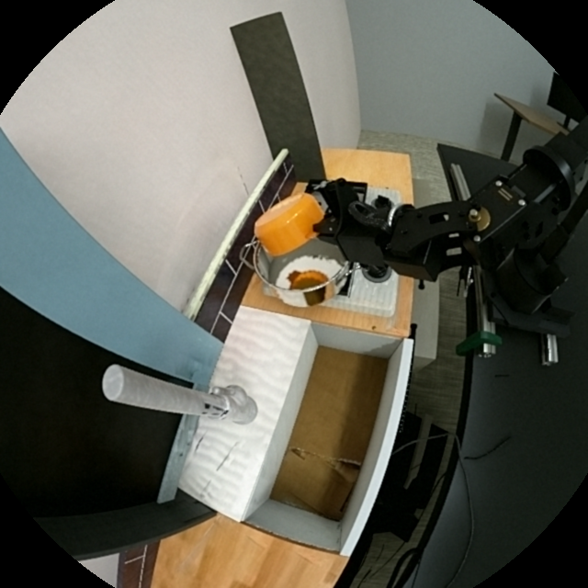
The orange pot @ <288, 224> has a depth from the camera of 0.253 metres.
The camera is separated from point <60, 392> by 0.110 metres.
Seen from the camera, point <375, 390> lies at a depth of 0.425 metres.
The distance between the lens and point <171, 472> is 0.228 metres.
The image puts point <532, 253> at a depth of 0.227 metres.
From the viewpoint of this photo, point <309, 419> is 0.424 metres away.
